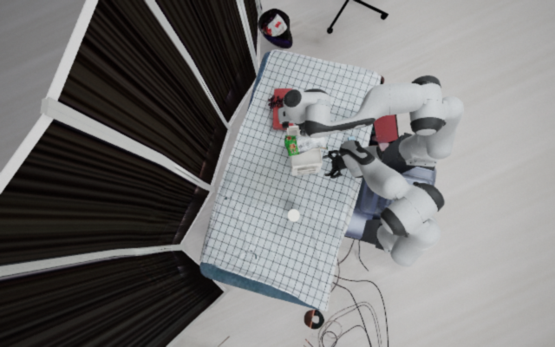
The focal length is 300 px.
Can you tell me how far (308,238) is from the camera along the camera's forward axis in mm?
1635

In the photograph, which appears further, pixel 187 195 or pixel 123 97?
pixel 187 195

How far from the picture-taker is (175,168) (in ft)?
5.049

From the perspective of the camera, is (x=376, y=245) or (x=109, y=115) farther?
(x=376, y=245)

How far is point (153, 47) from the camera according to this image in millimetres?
1107

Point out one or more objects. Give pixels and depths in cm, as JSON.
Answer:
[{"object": "snack bag", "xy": [292, 147], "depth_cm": 145.0}, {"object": "waste bin", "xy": [270, 27], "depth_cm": 233.8}]

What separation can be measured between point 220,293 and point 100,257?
1.076 meters

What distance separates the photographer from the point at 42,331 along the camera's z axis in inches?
32.64

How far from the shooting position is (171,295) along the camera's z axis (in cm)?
155.2

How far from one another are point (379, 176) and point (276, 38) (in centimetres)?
177.1

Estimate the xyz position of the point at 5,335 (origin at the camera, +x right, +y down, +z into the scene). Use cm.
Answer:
(-68.1, 40.5, 74.3)

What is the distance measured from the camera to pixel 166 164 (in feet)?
4.603

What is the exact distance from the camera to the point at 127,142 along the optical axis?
108.1 cm

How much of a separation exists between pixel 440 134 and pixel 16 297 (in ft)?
5.084

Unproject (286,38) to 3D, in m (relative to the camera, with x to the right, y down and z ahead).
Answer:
(0.074, -1.089, 2.395)

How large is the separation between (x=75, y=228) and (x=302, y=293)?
1.099 meters

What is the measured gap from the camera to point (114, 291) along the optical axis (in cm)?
119.3

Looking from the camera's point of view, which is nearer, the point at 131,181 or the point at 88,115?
the point at 88,115
